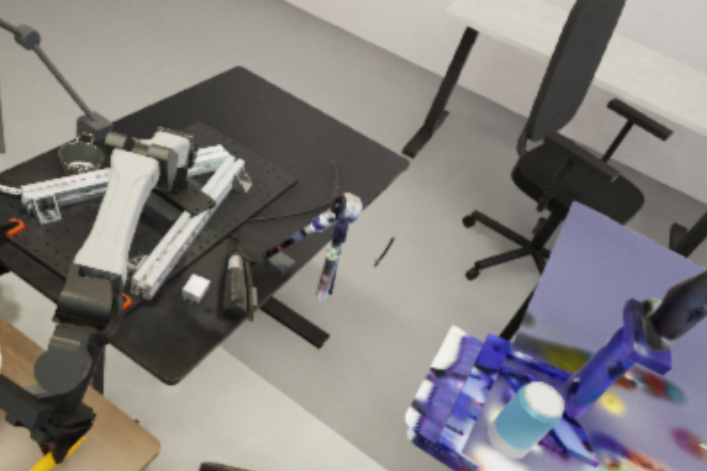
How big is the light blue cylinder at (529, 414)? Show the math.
Real size: about 14.3 cm
Opposite edges: (495, 449), (555, 389)
Size in the image = sqrt((555 - 495)^2 + (449 - 389)^2) = 85 px
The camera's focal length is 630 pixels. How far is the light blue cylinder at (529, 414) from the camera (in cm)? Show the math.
Depth = focal length * real size / size in the image = 630 * 14.3 / 85 = 106.0 cm
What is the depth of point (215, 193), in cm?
134.3
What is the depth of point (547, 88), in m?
2.171
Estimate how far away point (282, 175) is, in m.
1.521
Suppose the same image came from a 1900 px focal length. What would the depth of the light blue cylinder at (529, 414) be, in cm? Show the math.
Depth = focal length * real size / size in the image = 1900 * 14.3 / 85 = 319.6 cm
